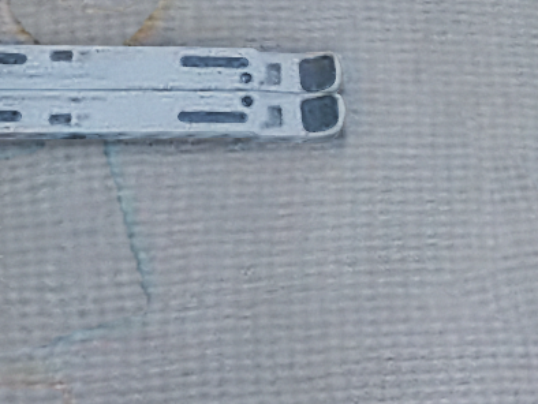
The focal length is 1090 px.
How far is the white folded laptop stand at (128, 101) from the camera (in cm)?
73.8
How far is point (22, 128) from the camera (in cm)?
70.3
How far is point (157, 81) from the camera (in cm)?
73.6
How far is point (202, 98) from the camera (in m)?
0.739
